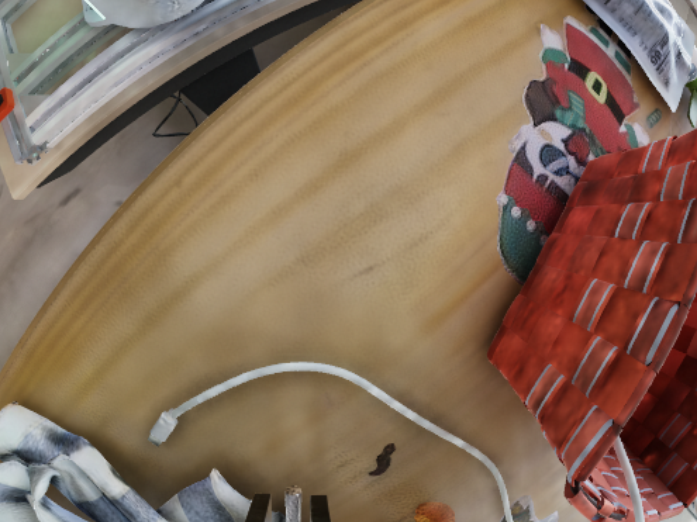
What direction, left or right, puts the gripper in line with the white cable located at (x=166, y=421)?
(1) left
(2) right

1

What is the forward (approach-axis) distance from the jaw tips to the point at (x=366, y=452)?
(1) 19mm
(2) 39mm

1

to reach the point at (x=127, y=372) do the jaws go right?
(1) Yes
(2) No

2

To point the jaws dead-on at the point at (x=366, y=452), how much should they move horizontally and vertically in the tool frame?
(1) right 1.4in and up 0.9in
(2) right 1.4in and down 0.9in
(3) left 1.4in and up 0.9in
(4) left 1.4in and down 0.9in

1

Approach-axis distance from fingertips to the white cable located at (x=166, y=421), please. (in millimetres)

8mm

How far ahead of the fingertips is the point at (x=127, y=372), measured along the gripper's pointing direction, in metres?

0.007m

